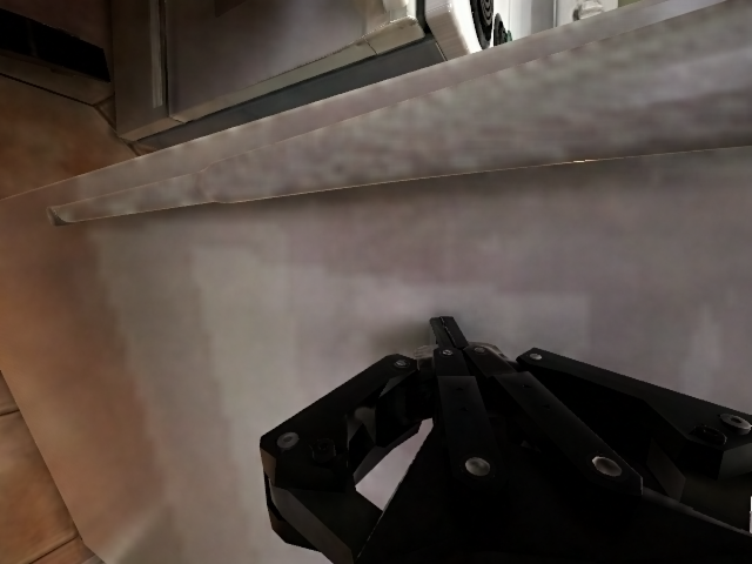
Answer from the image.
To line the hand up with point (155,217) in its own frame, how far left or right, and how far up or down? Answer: The alignment correction needed for point (155,217) in the tool frame is 0.209 m left and 0.051 m up.
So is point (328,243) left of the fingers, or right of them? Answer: I'd say left.
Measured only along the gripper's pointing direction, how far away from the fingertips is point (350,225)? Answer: 0.026 m or so.
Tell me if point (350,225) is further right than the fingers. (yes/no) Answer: no
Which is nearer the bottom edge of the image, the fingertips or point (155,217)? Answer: The fingertips are closer to the bottom edge than point (155,217).
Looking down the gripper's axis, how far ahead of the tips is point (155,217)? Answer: Roughly 0.112 m ahead of the tips.
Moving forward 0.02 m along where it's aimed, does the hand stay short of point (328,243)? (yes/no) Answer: yes
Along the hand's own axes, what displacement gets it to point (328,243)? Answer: It's 0.060 m left, 0.042 m up and 0.034 m forward in the gripper's frame.
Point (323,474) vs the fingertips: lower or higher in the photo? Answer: Point (323,474) is lower in the photo.
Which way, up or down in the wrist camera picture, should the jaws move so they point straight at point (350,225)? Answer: The answer is up.
